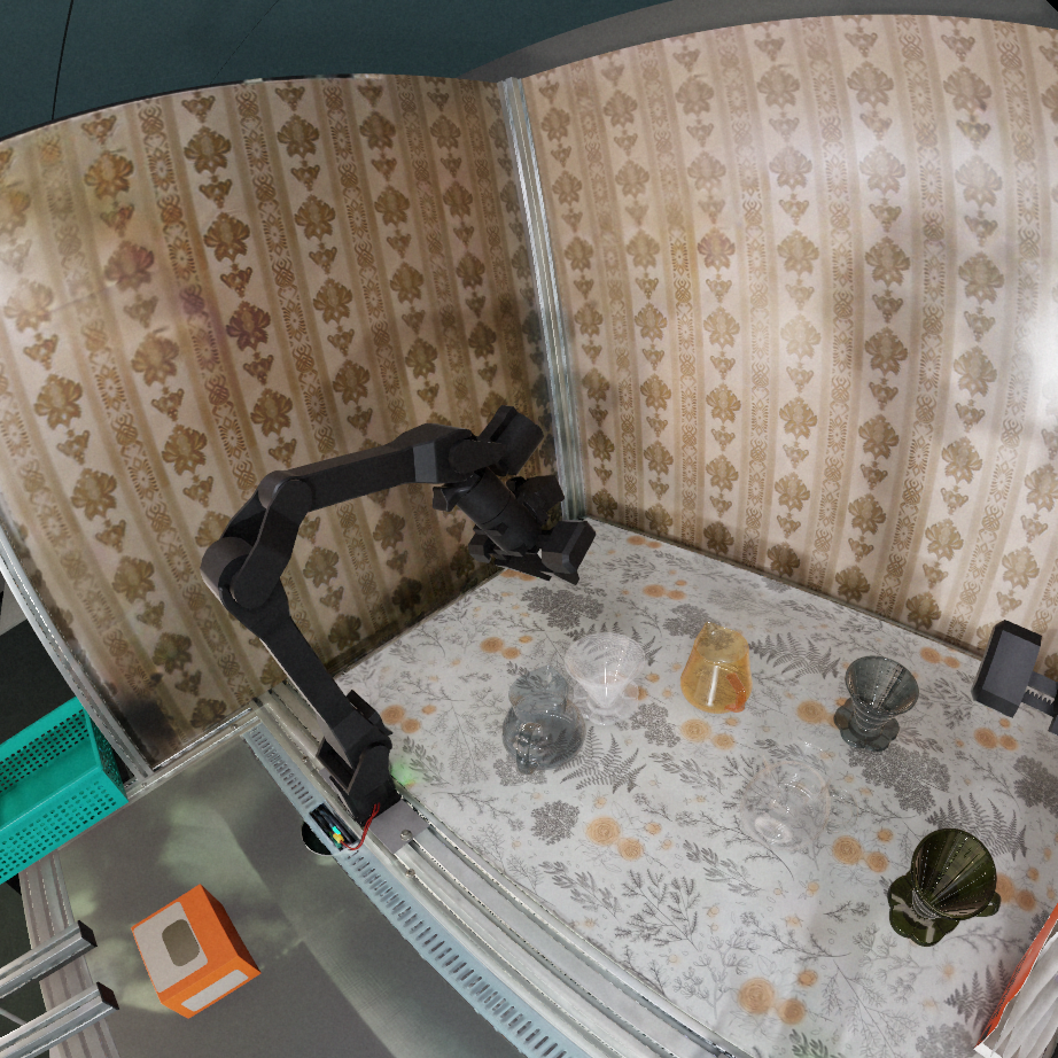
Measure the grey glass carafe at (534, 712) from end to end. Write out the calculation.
Actual span ~ 12.3 cm
Edges: (518, 677), (559, 766)
Apparent span = sqrt((559 - 518)**2 + (766 - 677)**2) = 98 px
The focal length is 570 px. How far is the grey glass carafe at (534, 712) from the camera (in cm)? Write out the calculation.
Distance from the camera = focal length * actual span / apparent span = 570 * 12.3 / 98 = 71.5 cm
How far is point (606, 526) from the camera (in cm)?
117.7
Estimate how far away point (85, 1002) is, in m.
0.429
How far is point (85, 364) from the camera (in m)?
0.568
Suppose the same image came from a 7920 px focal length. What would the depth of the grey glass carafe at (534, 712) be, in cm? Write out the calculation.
Distance from the camera = focal length * actual span / apparent span = 7920 * 12.3 / 98 = 994.0 cm
